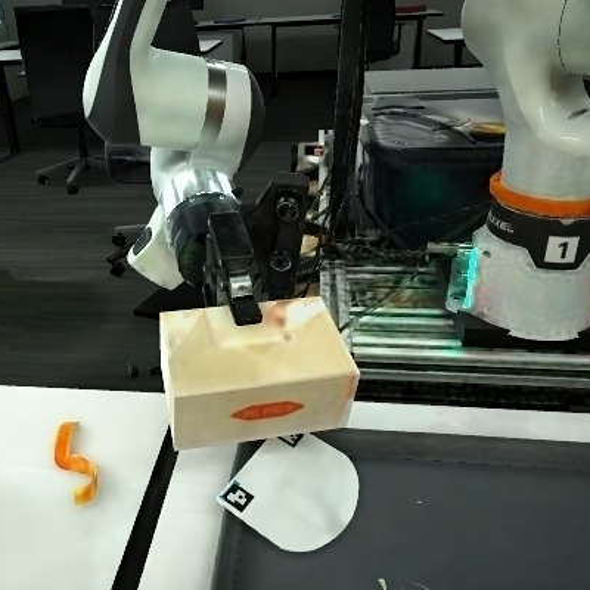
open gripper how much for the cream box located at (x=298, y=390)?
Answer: Approximately 8.7 cm
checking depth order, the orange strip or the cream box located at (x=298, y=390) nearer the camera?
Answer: The cream box
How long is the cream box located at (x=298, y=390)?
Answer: Approximately 14.0 cm
